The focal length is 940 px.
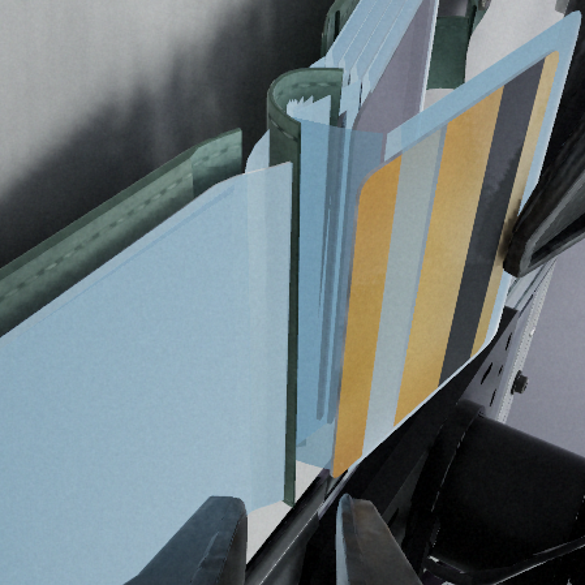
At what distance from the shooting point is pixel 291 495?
0.21m

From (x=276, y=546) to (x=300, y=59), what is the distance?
161 mm

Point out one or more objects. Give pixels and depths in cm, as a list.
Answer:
- gold card [448,306]: 19.7 cm

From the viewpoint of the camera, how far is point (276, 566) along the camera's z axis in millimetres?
300

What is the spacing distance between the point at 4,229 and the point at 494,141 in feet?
0.29

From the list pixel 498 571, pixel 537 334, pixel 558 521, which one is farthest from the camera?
pixel 537 334

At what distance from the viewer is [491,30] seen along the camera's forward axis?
306 millimetres

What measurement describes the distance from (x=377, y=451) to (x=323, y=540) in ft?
0.17

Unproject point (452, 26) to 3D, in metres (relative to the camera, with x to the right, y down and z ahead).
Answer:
(0.040, -0.067, 0.235)

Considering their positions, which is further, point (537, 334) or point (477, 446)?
point (537, 334)

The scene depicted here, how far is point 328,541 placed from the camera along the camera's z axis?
12.42 inches

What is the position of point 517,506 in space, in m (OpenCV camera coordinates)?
(0.085, 0.080, 0.356)

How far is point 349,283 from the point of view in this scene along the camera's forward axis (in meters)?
0.16

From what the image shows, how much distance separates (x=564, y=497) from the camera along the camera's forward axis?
355 mm

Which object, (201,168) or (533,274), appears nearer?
(201,168)

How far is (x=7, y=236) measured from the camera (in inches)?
4.89

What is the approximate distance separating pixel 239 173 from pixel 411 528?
0.827 ft

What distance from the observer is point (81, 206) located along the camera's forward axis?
5.39 inches
